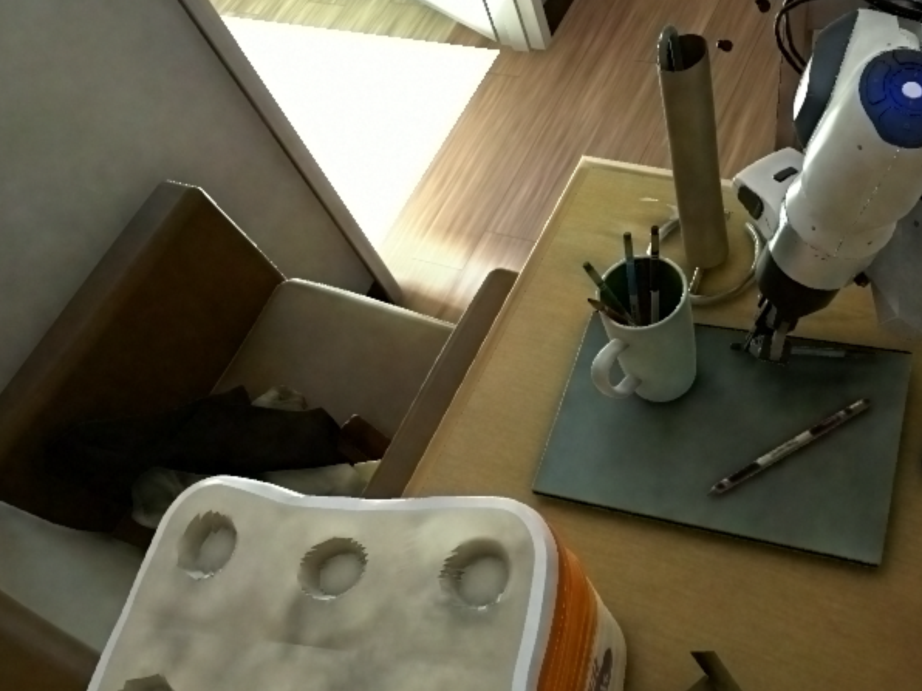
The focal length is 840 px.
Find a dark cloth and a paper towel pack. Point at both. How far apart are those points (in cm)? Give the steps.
Dark cloth: pixel (79, 461), depth ≈ 124.8 cm
Paper towel pack: pixel (463, 643), depth ≈ 51.8 cm
Offset across the image ≈ 66.9 cm
Depth offset = 124.8 − 51.8 = 73.0 cm
Distance = √(offset across the image² + depth offset²) = √(66.9² + 73.0²) = 99.0 cm
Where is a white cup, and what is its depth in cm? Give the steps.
Pixel: (661, 350)
Edges: (604, 329), (694, 329)
Apparent span = 694 − 604 = 90 px
True span ≈ 8.8 cm
Distance = focal length × true span / apparent span = 840 × 8.8 / 90 = 82.1 cm
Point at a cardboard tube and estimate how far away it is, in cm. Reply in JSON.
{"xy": [695, 135], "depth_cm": 78.7}
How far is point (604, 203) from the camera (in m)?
1.058
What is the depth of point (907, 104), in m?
0.542
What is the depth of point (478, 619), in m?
0.524
